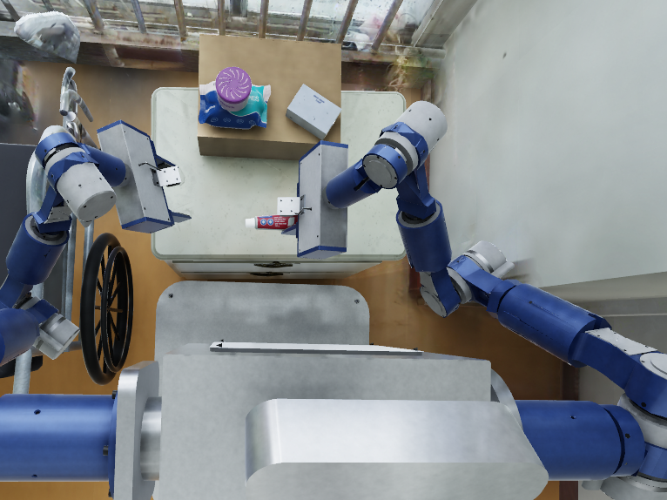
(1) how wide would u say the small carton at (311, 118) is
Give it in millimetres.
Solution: about 87 millimetres
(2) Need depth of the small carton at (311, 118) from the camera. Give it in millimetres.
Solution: about 914 millimetres
